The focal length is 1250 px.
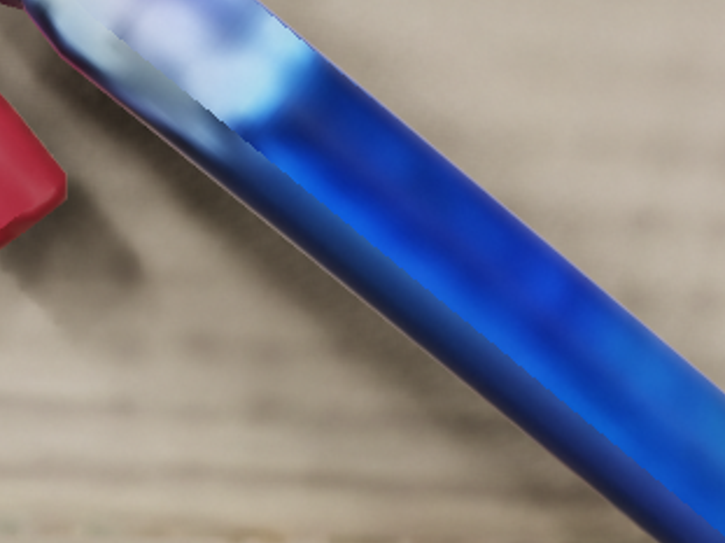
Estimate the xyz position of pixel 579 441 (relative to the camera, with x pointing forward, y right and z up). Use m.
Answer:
(0.069, 0.011, -0.009)

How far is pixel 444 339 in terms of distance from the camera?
0.220ft

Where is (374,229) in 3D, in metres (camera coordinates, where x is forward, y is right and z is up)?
(0.064, 0.000, 0.002)

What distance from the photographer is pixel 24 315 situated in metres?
0.081

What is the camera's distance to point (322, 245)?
0.065m

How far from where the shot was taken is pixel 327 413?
8.6 cm

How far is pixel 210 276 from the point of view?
8.2 cm

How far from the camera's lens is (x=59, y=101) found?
7.7 centimetres

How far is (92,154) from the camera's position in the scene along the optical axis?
0.256 feet

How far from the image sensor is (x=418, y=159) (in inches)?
2.57

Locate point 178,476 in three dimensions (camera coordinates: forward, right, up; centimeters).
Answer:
(8.6, -1.3, -1.4)

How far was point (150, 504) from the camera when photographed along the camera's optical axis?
8.6 cm
